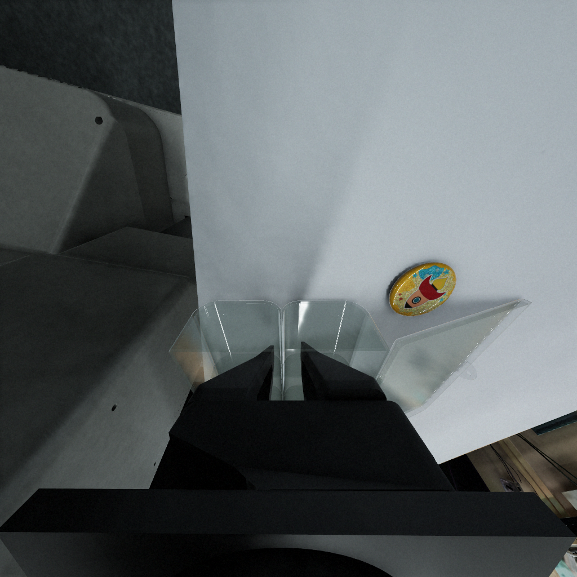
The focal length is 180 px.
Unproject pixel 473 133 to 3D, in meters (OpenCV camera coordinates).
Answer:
(0.083, -0.070, 0.082)

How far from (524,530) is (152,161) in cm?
52.2

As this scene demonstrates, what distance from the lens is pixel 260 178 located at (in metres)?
0.090

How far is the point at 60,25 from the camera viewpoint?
1.434 feet

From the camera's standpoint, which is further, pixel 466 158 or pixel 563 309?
pixel 563 309

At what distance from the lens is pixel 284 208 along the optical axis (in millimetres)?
99

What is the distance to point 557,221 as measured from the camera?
105mm

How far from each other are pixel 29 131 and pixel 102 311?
1.067 ft

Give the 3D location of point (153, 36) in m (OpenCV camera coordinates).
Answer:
(-0.333, -0.622, 0.448)

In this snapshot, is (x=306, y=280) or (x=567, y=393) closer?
(x=306, y=280)

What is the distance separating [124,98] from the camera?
0.508 meters

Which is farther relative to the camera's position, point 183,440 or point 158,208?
point 158,208

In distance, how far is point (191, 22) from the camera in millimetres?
62

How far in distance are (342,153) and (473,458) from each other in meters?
1.970

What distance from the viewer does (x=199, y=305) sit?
135mm

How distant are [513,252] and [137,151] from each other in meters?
0.492

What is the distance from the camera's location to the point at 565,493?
81.0cm
